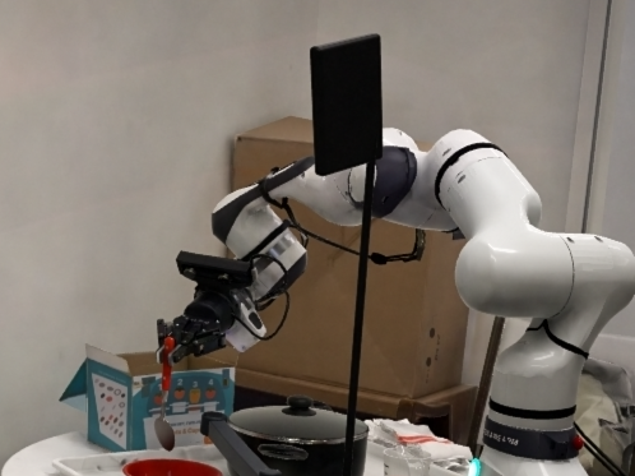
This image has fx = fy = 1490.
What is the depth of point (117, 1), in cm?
309.5
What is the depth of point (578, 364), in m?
1.921
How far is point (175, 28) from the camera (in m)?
3.271
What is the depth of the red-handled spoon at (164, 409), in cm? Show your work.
Physical size ≈ 15.8 cm
Edge pixels: (164, 353), (164, 447)
Size in the image = 447 − 353 = 94 px
Depth = focal length × physical size ÷ size in the image = 1490 × 15.8 ÷ 94 = 250.4 cm
